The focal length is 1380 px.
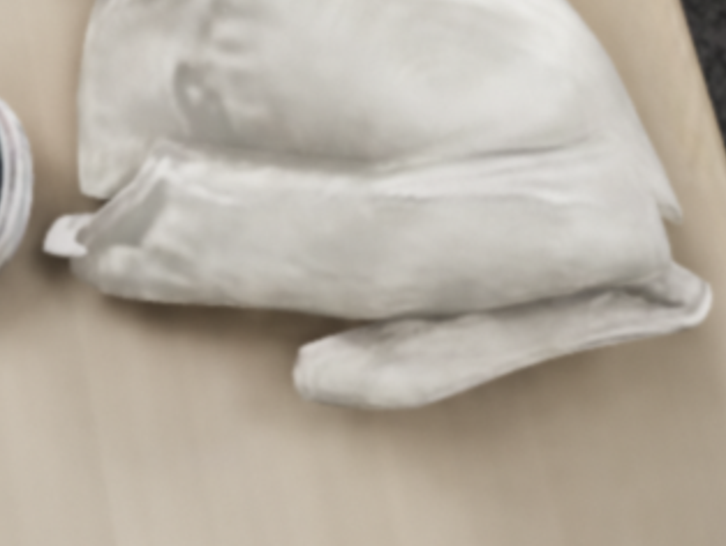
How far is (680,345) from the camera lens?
41.6 cm

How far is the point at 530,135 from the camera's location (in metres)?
0.364

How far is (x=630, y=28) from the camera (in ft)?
1.428

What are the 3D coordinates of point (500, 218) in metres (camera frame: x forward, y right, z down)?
(0.361, 0.036, -0.014)

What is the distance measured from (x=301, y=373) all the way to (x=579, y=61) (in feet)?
0.375

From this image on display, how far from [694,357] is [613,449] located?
0.037m

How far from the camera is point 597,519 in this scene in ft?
1.340

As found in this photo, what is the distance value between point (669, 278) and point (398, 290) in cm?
7.3

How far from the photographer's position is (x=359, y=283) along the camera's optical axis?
14.69 inches

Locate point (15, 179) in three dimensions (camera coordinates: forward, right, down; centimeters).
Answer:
(40.7, -9.9, -2.7)

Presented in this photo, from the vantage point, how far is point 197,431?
423 mm

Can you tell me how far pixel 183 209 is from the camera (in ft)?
1.293

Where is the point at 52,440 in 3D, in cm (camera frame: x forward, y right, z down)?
(42.6, -9.1, 4.9)

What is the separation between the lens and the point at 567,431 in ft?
1.358

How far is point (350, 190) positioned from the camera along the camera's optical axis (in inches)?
14.66
